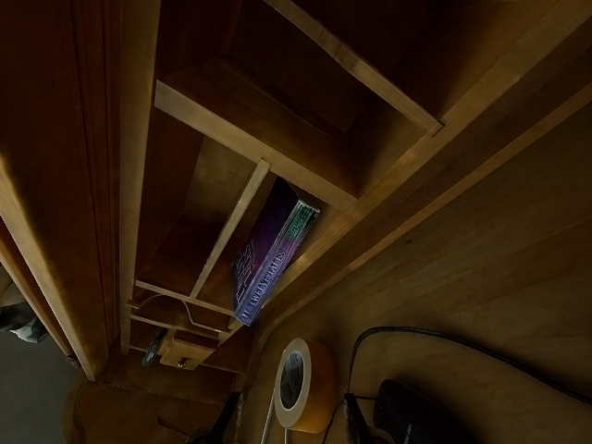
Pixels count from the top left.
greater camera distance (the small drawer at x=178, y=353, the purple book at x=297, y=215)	the small drawer
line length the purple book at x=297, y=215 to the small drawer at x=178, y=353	440 millimetres
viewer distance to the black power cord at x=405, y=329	252 millimetres
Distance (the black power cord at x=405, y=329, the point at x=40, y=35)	351 millimetres
